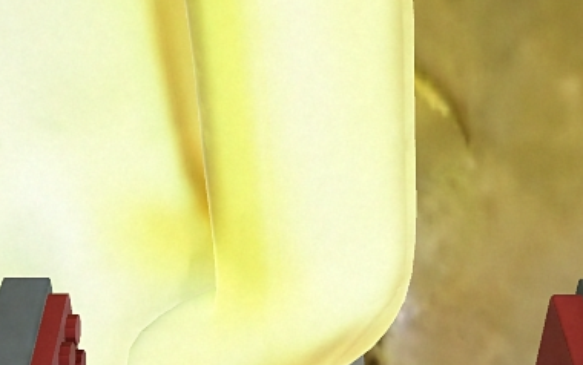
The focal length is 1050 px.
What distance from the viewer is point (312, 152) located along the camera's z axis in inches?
4.71

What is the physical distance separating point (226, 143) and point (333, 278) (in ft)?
0.072

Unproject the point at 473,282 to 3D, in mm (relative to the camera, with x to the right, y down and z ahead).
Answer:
(42, 23, 247)

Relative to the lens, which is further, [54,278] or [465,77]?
[465,77]

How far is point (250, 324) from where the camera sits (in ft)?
0.424

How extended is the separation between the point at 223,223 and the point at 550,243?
118 mm

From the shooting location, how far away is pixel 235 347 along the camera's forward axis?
134 millimetres

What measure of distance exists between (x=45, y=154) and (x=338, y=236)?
4.7 centimetres

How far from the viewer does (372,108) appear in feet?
0.404

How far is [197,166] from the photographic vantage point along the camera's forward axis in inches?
6.24

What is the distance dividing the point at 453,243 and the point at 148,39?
0.395 ft

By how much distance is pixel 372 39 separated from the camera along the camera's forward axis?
4.72 inches

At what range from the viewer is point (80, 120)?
146 mm

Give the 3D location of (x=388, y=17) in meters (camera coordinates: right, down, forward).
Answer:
(0.011, -0.019, 0.121)

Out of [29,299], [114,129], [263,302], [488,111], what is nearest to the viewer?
[29,299]

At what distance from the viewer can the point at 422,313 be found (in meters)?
0.264

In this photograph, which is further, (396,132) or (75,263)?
(75,263)

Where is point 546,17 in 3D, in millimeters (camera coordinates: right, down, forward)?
(50, -33, 209)

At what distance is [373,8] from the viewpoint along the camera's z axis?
0.119 metres

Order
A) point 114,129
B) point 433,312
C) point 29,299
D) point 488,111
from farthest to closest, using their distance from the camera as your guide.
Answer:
point 433,312
point 488,111
point 114,129
point 29,299

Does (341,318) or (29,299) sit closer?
(29,299)

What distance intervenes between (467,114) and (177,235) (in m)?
0.095

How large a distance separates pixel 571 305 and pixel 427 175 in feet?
0.471
